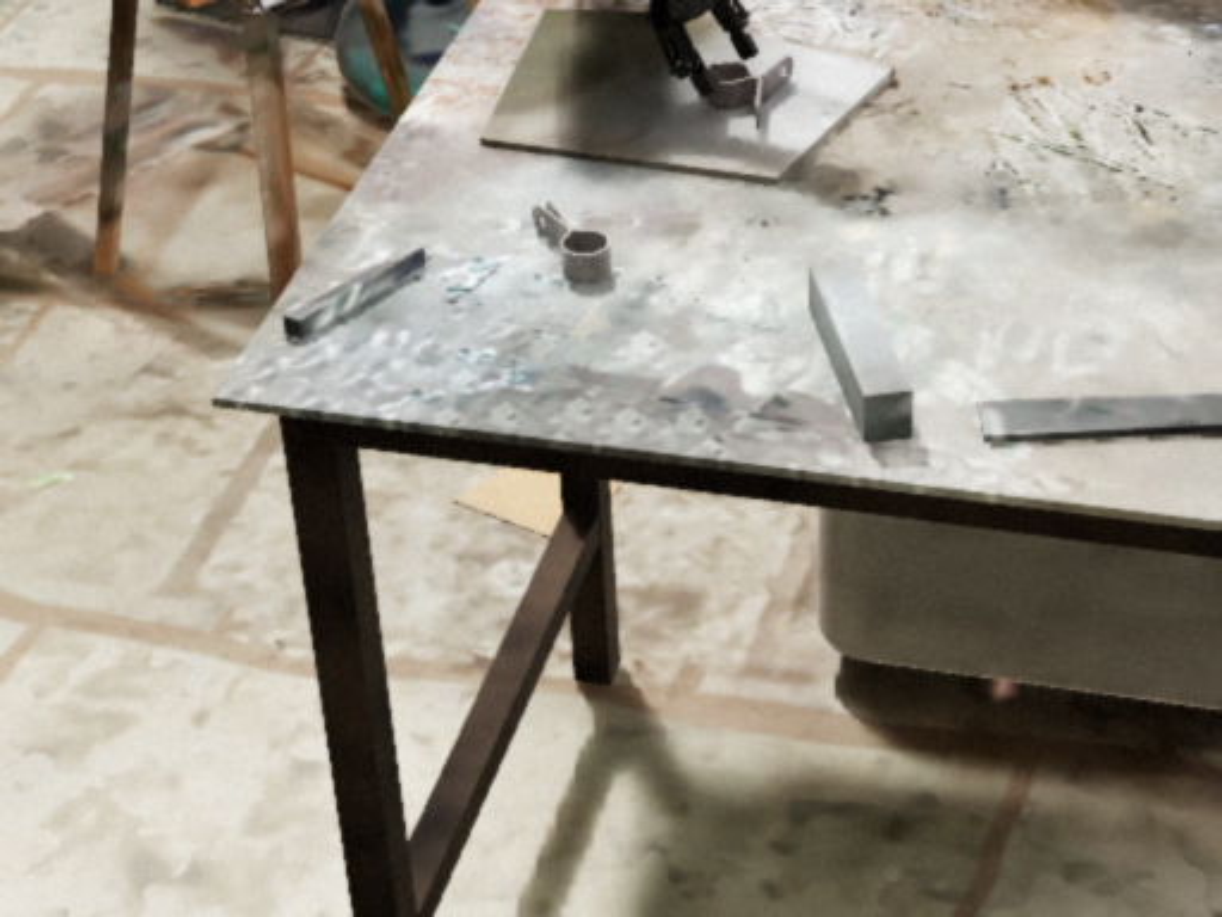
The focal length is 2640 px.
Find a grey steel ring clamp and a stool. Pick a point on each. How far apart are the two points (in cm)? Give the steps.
Grey steel ring clamp: at (736, 75), depth ≈ 215.4 cm
Stool: at (273, 89), depth ≈ 307.8 cm
Difference in the image plane ≈ 50.9 cm
Depth difference = 307.8 − 215.4 = 92.4 cm
Distance = √(difference in the image plane² + depth difference²) = √(50.9² + 92.4²) = 105.5 cm
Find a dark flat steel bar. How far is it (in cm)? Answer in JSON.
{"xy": [1015, 416], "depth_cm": 178.0}
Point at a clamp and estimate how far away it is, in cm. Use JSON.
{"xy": [583, 261], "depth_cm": 193.8}
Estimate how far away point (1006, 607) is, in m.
2.612
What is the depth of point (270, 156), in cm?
310.8
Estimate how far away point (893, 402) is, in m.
1.757
